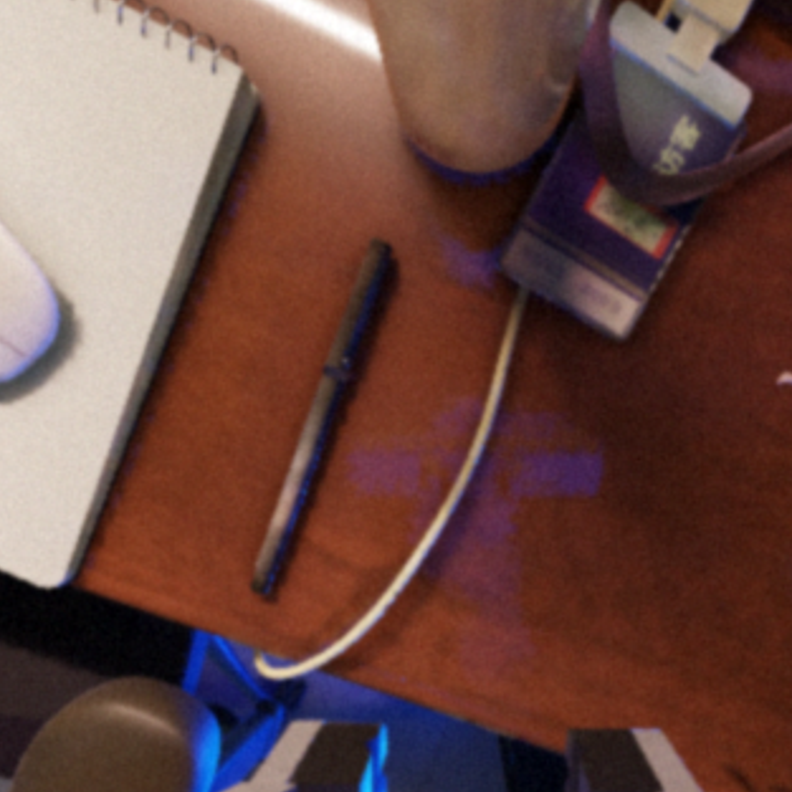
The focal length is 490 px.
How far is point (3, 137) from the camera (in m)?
0.174
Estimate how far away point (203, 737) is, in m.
0.299
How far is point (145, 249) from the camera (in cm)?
17.9
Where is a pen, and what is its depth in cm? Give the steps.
Position in the image: (378, 259)
Edges: (255, 591), (384, 241)
Size in the image = √((384 − 255)² + (591 − 241)²) = 373 px
Actual size ≈ 14.6 cm
Depth = focal length × actual size / size in the image = 490 × 14.6 / 373 = 19.2 cm
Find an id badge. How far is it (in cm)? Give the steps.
Position in the image: (585, 266)
Edges: (536, 185), (670, 263)
Size in the image = √((670 − 536)² + (263 − 185)²) = 155 px
Actual size ≈ 5.9 cm
Depth = focal length × actual size / size in the image = 490 × 5.9 / 155 = 18.7 cm
